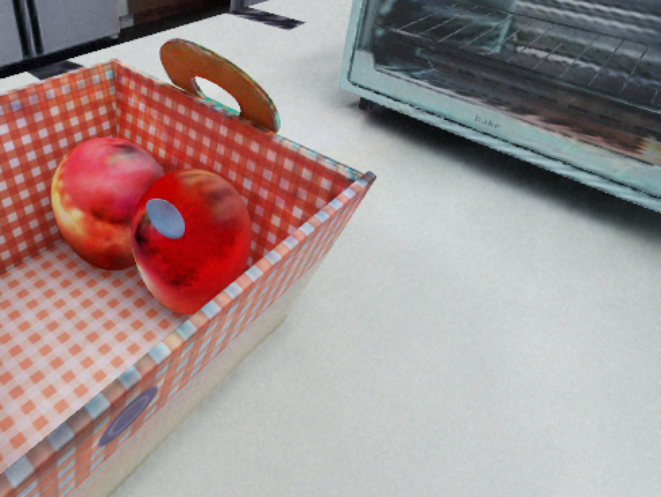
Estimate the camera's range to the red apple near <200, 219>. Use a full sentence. The range from the camera to the red apple near <200, 219> is 21 cm.
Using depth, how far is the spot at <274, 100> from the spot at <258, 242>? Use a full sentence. The straight-line distance between the spot at <274, 100> and the spot at <258, 242> is 26 cm.
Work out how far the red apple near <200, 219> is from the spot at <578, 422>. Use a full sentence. Between the red apple near <200, 219> and the spot at <578, 422>, the distance is 20 cm.
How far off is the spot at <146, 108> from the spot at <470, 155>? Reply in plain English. Straight-line distance, the spot at <470, 155> to the spot at <146, 108>: 29 cm.
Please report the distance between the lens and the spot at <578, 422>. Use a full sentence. From the viewpoint of this photo, the spot at <578, 422> is 28 cm away.
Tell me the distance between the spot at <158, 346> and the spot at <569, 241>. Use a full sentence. The 3D distance between the spot at <158, 346> and the spot at <569, 241> comes to 32 cm.
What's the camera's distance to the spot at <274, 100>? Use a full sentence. Along the camera's viewing axis, the spot at <274, 100> is 47 cm out.
